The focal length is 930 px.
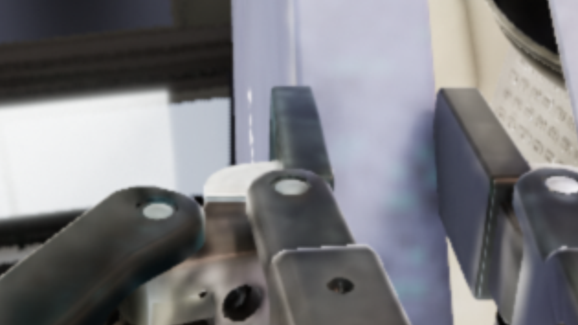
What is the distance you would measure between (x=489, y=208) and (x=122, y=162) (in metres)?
0.371

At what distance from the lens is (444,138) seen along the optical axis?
16.4 cm

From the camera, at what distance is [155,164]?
0.490 m

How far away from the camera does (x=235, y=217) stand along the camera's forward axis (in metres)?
0.129

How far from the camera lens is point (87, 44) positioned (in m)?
0.508

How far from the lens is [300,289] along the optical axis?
97 millimetres

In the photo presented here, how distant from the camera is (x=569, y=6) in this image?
16.8cm

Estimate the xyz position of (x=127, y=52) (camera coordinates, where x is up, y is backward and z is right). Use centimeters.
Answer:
(6.1, -50.8, -9.0)

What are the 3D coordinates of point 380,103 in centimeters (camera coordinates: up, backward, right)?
(1.1, -17.4, 1.7)

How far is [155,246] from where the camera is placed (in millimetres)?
112

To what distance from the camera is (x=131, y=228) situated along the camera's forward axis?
11.5 cm

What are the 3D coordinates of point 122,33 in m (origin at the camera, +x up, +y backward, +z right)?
(0.072, -0.511, -0.093)

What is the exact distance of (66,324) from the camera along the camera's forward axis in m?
0.099
